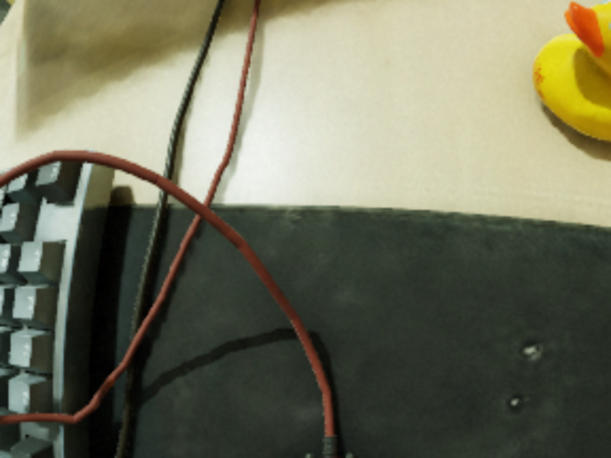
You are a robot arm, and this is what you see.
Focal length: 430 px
* **the red mouse cable located at 147,323 depth value:** 17.4 cm
* **camera-to-spot at 221,136 distance:** 20.6 cm
* **more distant of the spot at 30,75 / the spot at 111,204:** the spot at 30,75
* **estimated depth of the spot at 276,406:** 16.0 cm
* **the red mouse cable located at 147,323 distance from the spot at 221,136:** 9.3 cm
* **farther target (the spot at 30,196, the spot at 605,399):** the spot at 30,196
* **the spot at 298,357 depth value:** 16.5 cm
